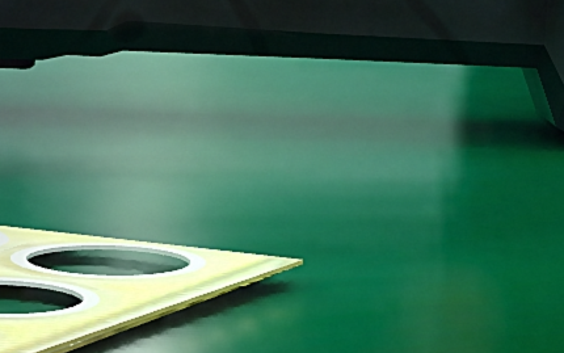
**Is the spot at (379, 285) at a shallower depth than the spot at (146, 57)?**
yes

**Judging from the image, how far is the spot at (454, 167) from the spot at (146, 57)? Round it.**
0.12 m

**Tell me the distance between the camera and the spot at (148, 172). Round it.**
0.70 m

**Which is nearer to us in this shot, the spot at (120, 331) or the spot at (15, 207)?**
the spot at (120, 331)

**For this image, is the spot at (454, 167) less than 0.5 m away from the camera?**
no

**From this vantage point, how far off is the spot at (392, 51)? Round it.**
0.75 m

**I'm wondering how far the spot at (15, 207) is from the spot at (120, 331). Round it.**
0.10 m

